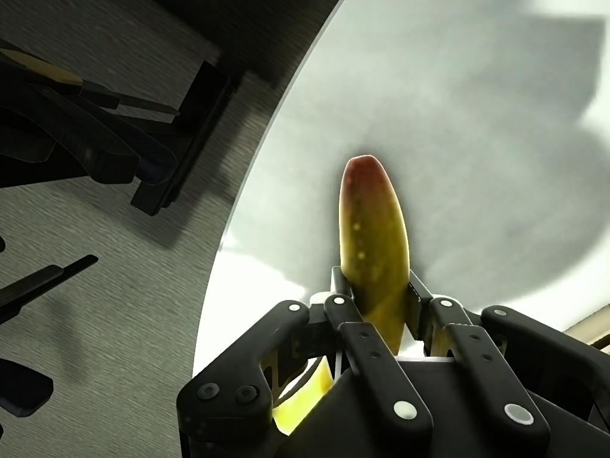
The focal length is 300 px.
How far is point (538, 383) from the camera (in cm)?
10.9
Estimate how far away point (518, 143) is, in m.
0.155
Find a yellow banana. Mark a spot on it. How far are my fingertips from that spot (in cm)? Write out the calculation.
Where the fingertips would meet: pixel (369, 282), depth ≈ 16.9 cm
Yellow banana: pixel (367, 200), depth ≈ 13.5 cm
Ahead = object depth - fingertip depth = 13.5 - 16.9 = -3.4 cm
Right of the fingertips ≈ -0.8 cm
Down from the fingertips ≈ -4.3 cm
Total distance = sqrt(ahead^2 + right^2 + down^2) = sqrt((-3.4)^2 + (-0.8)^2 + (-4.3)^2) = 5.5 cm
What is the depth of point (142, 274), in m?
0.989
